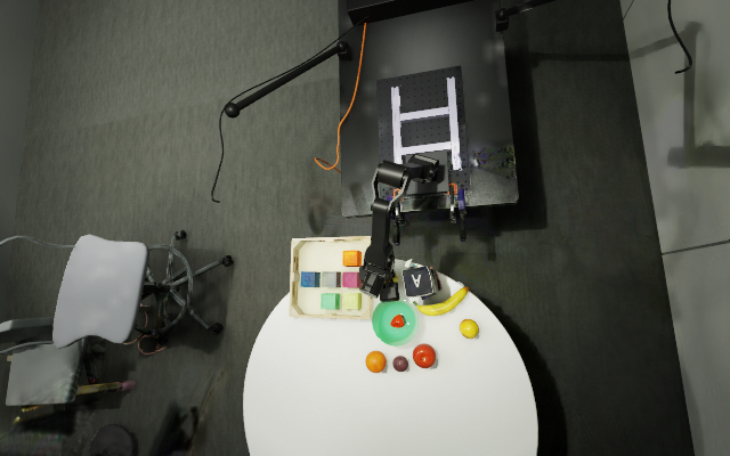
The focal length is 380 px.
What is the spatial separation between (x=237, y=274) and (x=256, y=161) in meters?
0.724

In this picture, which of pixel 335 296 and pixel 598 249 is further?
pixel 598 249

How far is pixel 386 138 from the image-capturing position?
1362 millimetres

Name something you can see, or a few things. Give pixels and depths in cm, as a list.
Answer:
- banana (440, 309): 122.6 cm
- green bowl (407, 310): 128.3 cm
- swivel chair (88, 306): 185.4 cm

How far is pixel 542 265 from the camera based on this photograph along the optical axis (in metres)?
1.879

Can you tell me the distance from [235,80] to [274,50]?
1.088ft

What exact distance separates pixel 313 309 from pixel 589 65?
1.840 m

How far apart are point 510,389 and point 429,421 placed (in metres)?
0.275

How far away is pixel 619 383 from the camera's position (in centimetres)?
171.8

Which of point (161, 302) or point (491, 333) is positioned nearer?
point (491, 333)

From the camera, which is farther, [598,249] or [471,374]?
[598,249]

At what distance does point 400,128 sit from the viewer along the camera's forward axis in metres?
1.346

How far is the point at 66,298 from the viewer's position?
190.5 cm

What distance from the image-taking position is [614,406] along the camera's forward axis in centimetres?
171.2

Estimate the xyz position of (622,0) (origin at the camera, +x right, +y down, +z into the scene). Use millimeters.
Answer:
(1299, -1149, 1923)

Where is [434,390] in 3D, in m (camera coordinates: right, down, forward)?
(0.223, 0.526, 1.232)

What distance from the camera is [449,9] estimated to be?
1384mm

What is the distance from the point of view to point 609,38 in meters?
1.942
